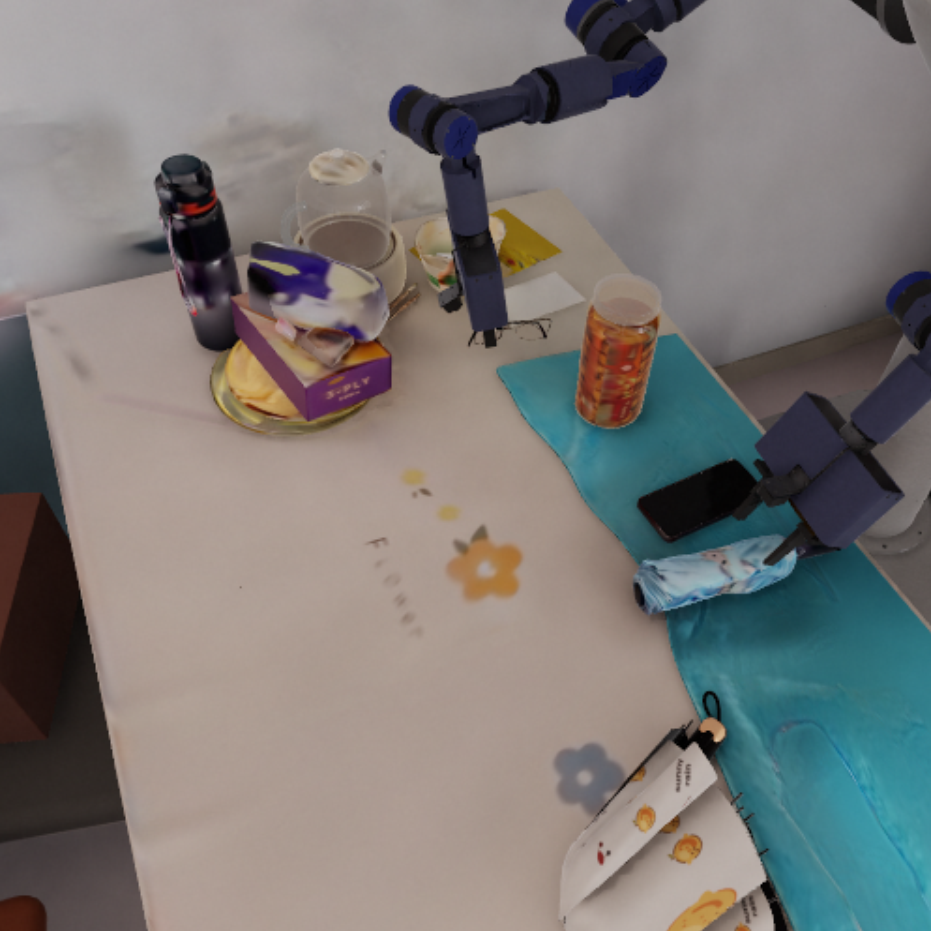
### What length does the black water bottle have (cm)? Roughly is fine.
Measured end to end, the black water bottle is approximately 28 centimetres.

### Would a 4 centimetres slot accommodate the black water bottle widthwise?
no

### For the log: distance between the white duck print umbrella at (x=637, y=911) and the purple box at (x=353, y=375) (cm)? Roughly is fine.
Taking depth into account, the white duck print umbrella at (x=637, y=911) and the purple box at (x=353, y=375) are 76 centimetres apart.

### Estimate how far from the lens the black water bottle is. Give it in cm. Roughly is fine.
The black water bottle lies at roughly 119 centimetres from the camera.

